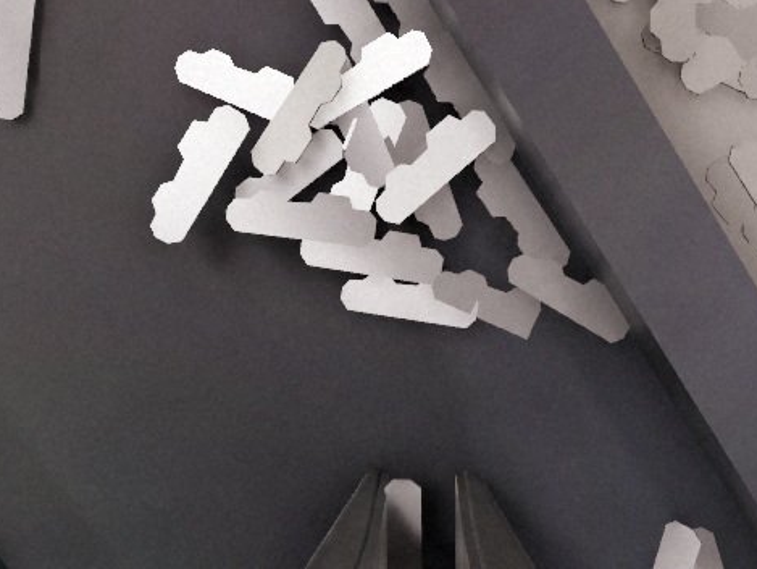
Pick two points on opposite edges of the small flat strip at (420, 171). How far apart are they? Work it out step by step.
Actual size ≈ 1.7 cm
Edges: (376, 210), (487, 114)
Apparent size = √((487 - 376)² + (210 - 114)²) = 147 px
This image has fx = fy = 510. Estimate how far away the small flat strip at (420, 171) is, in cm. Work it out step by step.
Depth = focal length · actual size / apparent size = 510 · 1.7 / 147 = 5.9 cm
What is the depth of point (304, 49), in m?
0.060
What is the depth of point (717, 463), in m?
0.061
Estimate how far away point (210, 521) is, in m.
0.065
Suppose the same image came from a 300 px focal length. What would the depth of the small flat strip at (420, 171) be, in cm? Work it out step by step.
Depth = focal length · actual size / apparent size = 300 · 1.7 / 147 = 3.5 cm
